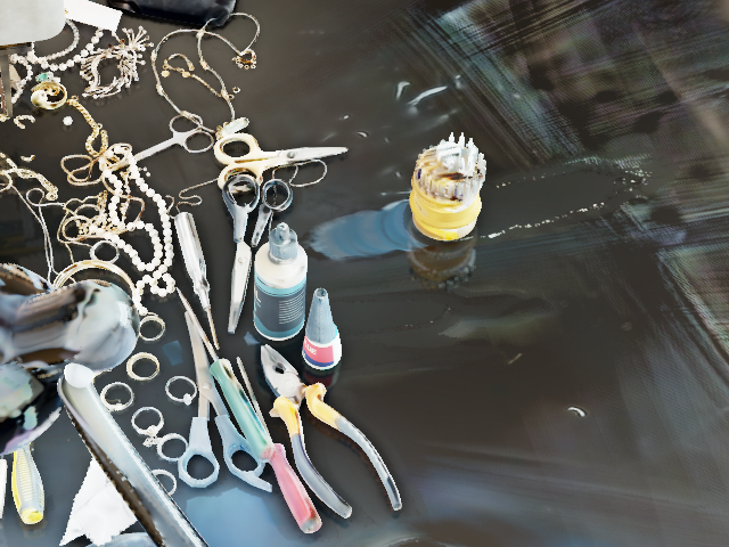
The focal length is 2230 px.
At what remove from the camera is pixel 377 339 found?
5.651ft

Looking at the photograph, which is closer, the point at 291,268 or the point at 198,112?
the point at 291,268

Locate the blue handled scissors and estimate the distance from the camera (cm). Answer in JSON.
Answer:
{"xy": [198, 430], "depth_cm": 165.7}

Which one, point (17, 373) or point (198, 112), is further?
point (198, 112)

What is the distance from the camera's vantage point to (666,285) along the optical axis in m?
1.763

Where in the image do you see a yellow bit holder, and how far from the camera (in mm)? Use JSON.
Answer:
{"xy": [441, 176], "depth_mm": 1729}

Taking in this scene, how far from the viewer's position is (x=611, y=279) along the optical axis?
1.764 metres

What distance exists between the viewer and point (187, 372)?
1.698 metres

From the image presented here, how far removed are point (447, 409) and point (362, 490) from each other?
9.7 centimetres

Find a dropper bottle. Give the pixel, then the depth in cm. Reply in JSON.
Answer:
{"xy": [289, 303], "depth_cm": 168.1}

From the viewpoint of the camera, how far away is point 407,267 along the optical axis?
176.5 centimetres

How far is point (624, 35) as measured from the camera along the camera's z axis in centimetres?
192.4

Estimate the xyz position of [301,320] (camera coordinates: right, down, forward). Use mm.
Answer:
(-49, 36, 1712)

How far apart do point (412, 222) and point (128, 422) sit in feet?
0.957

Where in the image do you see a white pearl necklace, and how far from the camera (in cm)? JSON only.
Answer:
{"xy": [171, 290], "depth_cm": 173.8}

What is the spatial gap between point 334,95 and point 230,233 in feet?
0.558

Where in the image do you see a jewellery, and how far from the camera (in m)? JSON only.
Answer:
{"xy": [120, 81], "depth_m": 1.865}

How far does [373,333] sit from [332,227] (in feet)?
0.356

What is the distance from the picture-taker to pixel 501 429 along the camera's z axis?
167.6 centimetres

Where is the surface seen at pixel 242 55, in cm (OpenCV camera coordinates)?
(-10.4, -18.6, 189.6)

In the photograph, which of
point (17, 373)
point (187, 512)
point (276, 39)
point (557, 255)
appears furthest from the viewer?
point (276, 39)

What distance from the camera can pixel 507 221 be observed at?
179.6cm
